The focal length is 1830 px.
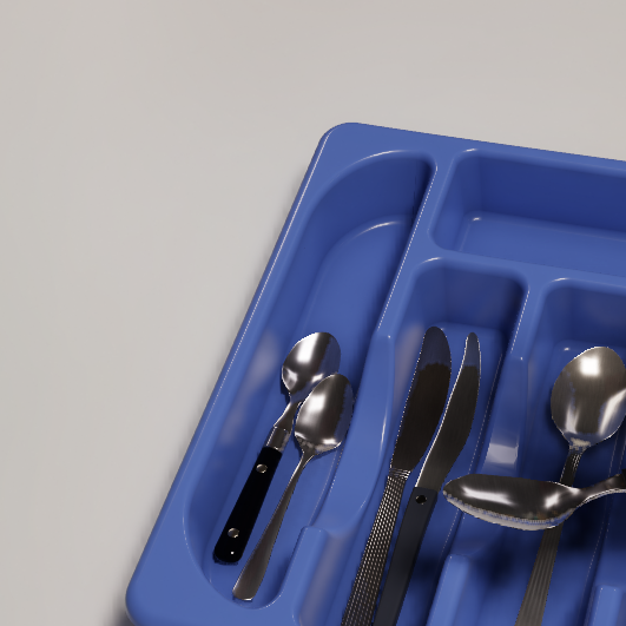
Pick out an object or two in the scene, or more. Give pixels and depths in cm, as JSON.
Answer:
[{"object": "silver spoon", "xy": [555, 503], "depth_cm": 81.1}, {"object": "steel teaspoon", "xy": [323, 422], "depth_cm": 93.9}, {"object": "ribbed spoon", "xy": [597, 406], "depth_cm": 93.7}]

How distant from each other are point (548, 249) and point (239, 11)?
29.7 cm

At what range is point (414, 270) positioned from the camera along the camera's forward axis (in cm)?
95.2

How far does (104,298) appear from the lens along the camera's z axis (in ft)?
3.344

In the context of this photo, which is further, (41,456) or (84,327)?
(84,327)

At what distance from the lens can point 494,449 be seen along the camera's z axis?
90.8 cm

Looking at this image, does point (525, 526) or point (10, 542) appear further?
point (10, 542)

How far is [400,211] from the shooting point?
1.039 metres

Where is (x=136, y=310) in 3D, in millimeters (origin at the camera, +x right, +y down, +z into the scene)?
(-98, -1, 1011)

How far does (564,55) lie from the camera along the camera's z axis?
1.137 meters

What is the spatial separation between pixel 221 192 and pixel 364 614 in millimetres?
312

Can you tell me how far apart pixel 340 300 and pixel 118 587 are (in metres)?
0.214

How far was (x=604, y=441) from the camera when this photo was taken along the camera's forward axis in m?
0.924

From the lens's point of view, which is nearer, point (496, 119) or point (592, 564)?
point (592, 564)

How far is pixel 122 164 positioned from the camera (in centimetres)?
109.6

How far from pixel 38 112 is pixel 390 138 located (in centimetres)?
24.5

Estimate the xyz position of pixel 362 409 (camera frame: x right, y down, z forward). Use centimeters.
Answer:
(2.5, 4.9, 92.7)

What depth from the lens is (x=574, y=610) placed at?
0.857 meters
